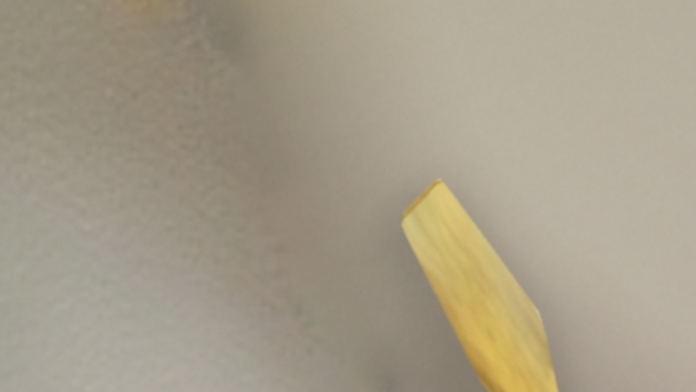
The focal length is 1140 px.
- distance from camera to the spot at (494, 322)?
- ~0.297 m
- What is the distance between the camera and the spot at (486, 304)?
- ~0.300 m
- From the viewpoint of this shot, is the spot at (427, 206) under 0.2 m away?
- no
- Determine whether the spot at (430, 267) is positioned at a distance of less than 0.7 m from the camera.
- yes
